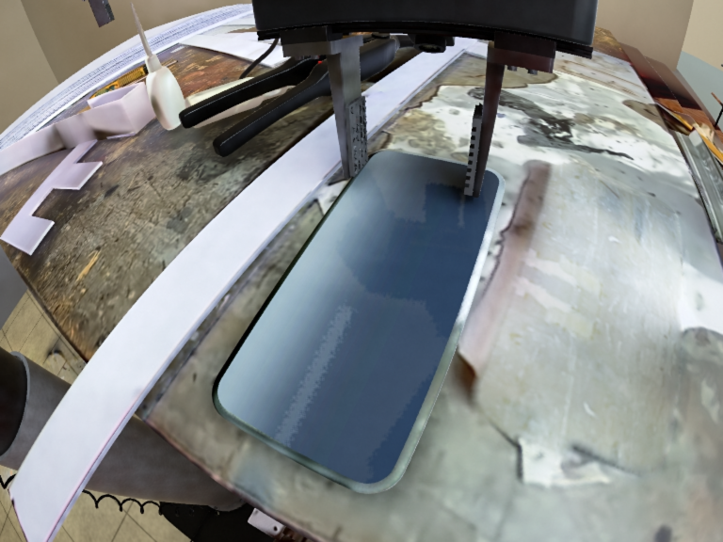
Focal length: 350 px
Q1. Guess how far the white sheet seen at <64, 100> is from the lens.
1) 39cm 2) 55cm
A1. 2

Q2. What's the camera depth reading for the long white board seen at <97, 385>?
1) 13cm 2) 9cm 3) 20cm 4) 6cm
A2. 1

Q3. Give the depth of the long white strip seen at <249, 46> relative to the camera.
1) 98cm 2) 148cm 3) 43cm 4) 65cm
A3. 3

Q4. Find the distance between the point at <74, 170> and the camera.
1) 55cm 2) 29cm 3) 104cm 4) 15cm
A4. 2

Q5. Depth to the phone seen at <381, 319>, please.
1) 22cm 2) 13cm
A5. 2

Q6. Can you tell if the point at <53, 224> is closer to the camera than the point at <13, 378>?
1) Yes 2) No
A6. 1

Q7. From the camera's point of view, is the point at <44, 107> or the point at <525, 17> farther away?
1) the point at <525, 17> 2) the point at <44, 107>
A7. 2

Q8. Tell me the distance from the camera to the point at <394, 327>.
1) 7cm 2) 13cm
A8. 2

